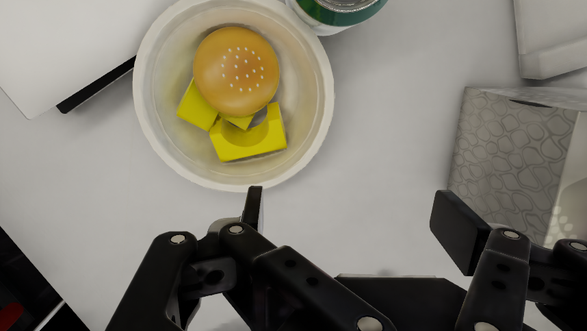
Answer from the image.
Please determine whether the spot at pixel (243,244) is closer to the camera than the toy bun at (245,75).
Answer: yes
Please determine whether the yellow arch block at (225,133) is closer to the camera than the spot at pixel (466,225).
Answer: no
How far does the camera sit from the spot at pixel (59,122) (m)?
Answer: About 0.317 m.
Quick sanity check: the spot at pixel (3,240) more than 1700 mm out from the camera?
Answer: no
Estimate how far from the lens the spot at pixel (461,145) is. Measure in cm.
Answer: 31.8 cm or so.
